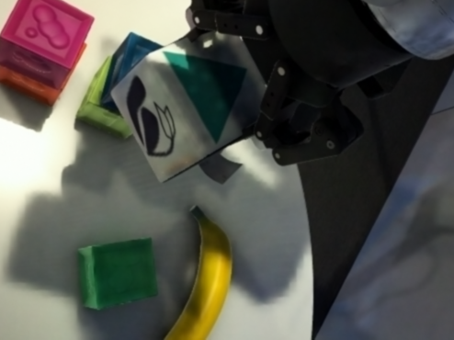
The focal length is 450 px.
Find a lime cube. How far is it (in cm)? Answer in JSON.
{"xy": [118, 125], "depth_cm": 45.7}
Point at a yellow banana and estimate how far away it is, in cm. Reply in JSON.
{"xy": [212, 298], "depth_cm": 46.3}
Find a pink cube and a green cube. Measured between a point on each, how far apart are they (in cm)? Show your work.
Pink cube: at (39, 50), depth ≈ 34.9 cm
Green cube: at (111, 281), depth ≈ 39.6 cm
Offset across the image ≈ 19.6 cm
Depth offset = 39.6 - 34.9 = 4.7 cm
Total distance = √(offset across the image² + depth offset²) = √(19.6² + 4.7²) = 20.2 cm
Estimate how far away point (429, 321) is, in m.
1.196
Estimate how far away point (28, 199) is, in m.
0.418
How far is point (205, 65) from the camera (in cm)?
30.6
